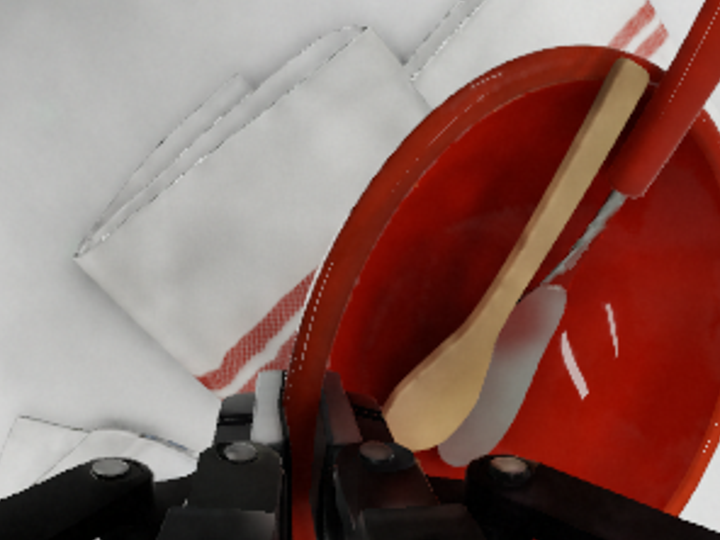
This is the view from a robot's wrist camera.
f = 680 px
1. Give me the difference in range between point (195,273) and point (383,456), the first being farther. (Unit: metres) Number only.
0.164
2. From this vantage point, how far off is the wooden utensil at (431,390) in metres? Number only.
0.178
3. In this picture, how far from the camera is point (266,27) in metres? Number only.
0.264
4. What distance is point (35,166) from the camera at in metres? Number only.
0.240
